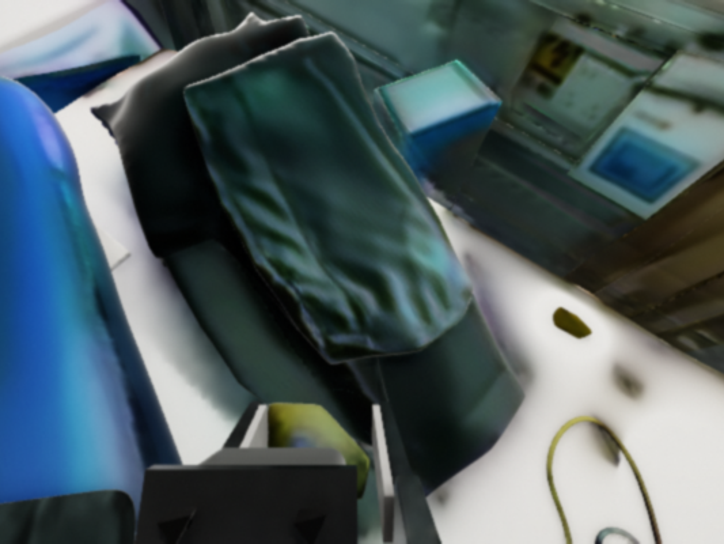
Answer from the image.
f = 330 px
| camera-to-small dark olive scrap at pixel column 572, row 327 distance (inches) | 14.9 |
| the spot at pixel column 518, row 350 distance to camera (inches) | 14.6 |
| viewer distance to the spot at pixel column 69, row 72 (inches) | 27.8 |
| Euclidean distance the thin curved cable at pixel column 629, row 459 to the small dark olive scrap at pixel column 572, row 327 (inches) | 5.1 |
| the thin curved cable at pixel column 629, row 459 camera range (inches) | 12.8 |
